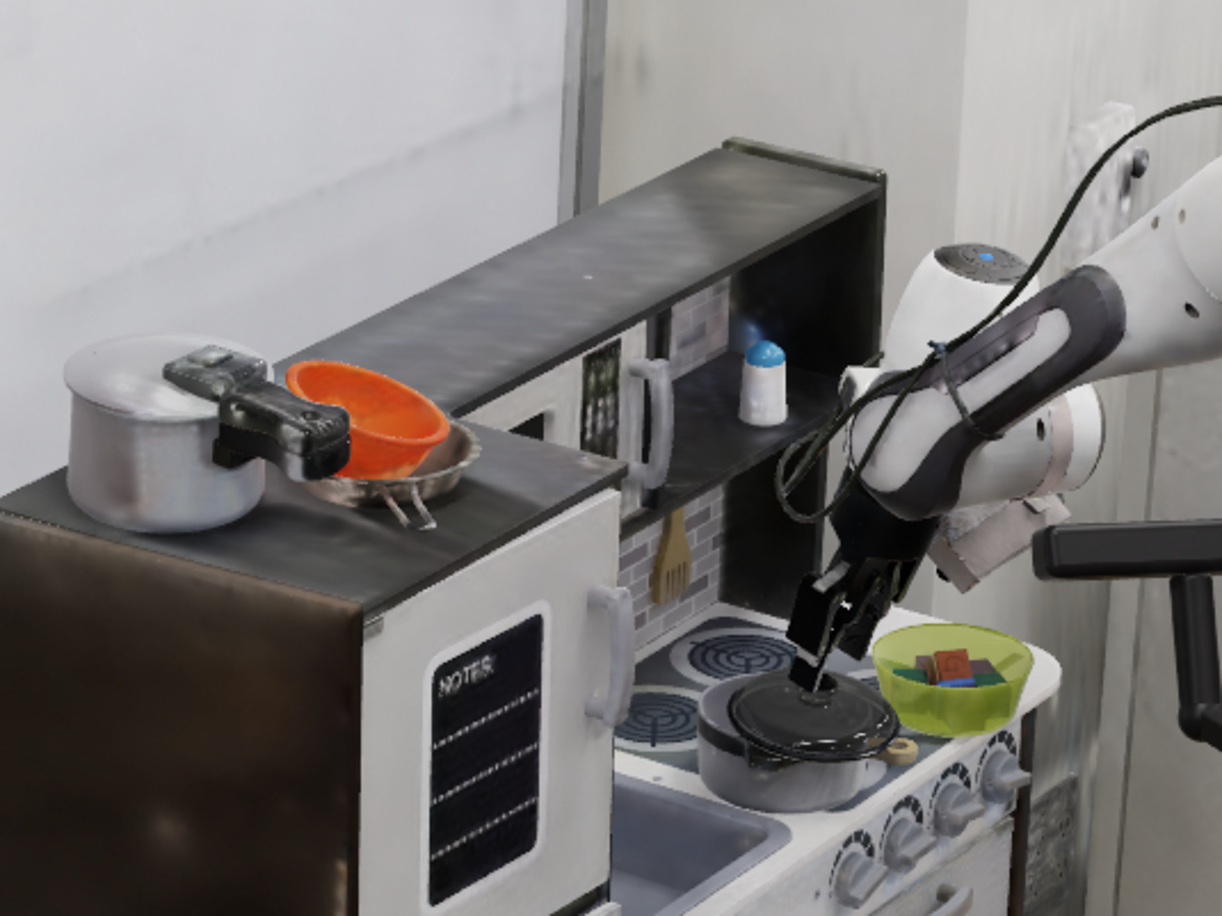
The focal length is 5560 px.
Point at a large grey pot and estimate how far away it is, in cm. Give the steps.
Pixel: (167, 462)
Edges: (195, 529), (212, 416)
Size in the image = sqrt((212 - 195)**2 + (529 - 416)**2) = 114 px
True size ~ 7.5 cm
Distance from the camera = focal length * true size / size in the image = 5560 * 7.5 / 114 = 365.8 cm
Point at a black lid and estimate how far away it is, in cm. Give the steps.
Pixel: (777, 706)
Edges: (726, 711), (899, 720)
Size in the image = sqrt((899 - 726)**2 + (720 - 711)**2) = 173 px
True size ~ 12.2 cm
Distance from the camera = focal length * true size / size in the image = 5560 * 12.2 / 173 = 392.1 cm
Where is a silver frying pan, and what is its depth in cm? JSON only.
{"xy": [368, 496], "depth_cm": 349.7}
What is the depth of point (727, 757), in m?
3.939
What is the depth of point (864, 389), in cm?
381.2
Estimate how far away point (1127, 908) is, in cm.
461.7
